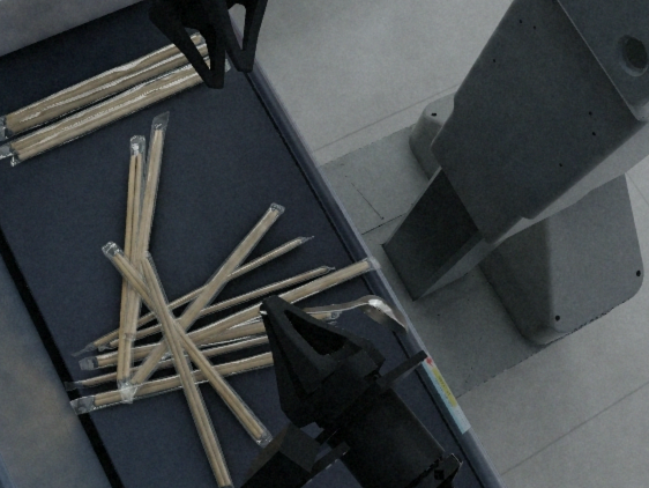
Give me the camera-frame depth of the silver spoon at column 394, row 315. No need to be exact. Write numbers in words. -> sixty-three centimetres
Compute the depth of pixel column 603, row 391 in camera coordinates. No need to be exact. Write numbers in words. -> one hundred seventy-five centimetres
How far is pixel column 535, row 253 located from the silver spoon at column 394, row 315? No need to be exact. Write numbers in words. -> eighty centimetres
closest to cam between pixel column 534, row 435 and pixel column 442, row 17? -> pixel column 534, row 435
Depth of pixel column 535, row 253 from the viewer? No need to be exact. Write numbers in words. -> one hundred thirty-eight centimetres
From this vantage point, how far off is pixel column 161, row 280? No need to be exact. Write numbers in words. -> eighty centimetres
